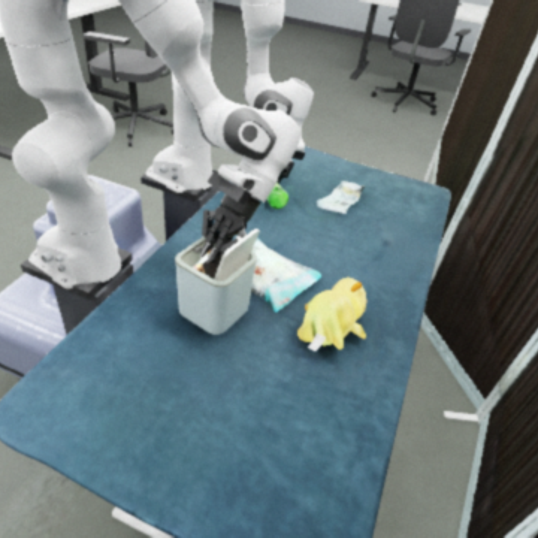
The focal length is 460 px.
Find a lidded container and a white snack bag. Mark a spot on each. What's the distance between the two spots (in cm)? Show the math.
Lidded container: pixel (218, 314), depth ≈ 98.7 cm
White snack bag: pixel (336, 203), depth ≈ 148.3 cm
Gap across the image ≈ 45.6 cm
Depth gap = 148.3 − 98.7 = 49.6 cm
Straight-line distance = √(gap across the image² + depth gap²) = √(45.6² + 49.6²) = 67.4 cm
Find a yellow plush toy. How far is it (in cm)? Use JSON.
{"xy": [344, 301], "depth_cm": 100.8}
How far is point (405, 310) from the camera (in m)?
1.16
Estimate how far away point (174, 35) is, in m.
0.76
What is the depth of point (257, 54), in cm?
131.0
